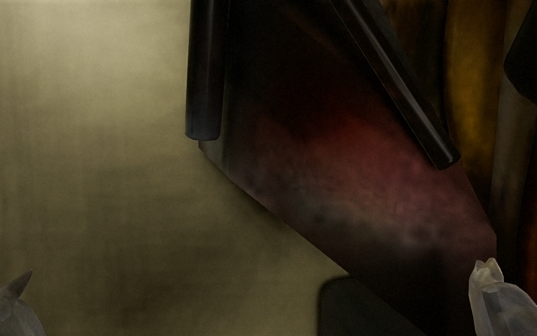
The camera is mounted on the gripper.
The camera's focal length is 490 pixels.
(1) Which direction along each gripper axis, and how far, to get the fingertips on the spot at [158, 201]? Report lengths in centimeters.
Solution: 4.8 cm left / 1.2 cm down / 12.3 cm forward.
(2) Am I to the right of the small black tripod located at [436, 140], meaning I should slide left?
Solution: Nope.
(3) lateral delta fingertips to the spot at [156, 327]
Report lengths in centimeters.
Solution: 5.1 cm left.
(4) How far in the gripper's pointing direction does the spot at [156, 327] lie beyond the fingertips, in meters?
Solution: 0.123 m.
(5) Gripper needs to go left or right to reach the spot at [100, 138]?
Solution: Left.
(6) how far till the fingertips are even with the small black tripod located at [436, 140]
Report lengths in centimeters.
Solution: 1.4 cm.
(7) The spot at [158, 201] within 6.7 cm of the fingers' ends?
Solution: Nope.
